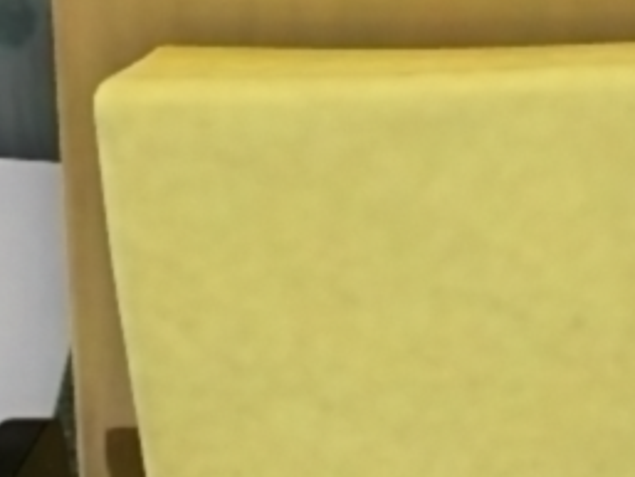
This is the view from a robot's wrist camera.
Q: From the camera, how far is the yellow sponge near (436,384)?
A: 88 millimetres
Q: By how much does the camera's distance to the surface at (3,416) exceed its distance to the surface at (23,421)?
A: 57 millimetres
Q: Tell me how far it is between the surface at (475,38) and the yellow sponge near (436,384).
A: 42 millimetres
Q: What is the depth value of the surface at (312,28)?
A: 98 millimetres
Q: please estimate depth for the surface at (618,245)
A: 80 millimetres
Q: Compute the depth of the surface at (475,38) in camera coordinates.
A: 97 millimetres
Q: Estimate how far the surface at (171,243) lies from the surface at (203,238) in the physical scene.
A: 3 millimetres
